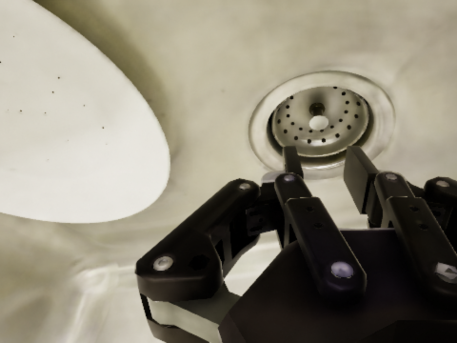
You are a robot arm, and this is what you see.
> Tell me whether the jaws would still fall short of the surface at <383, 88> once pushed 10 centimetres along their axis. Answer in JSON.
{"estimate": false}
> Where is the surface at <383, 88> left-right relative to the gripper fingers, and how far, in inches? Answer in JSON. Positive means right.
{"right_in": 2.0}
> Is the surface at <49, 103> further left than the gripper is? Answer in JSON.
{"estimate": true}
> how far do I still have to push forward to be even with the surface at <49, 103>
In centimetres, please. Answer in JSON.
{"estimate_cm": 5.3}
